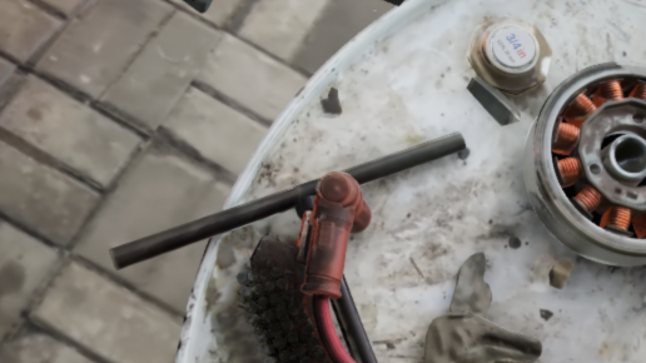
Q1. Is the breadth of the small metal cap located at column 502, row 48 smaller than 20mm?
A1. no

Q2. Compute the depth of the crumpled rag located at column 472, row 354 in camera coordinates. I need it in millimeters. Just the number.
A2. 459

Q3. How far off is the red cable connector located at column 323, row 254 from whoever took this picture in millimeters? Just the number.
A3. 437

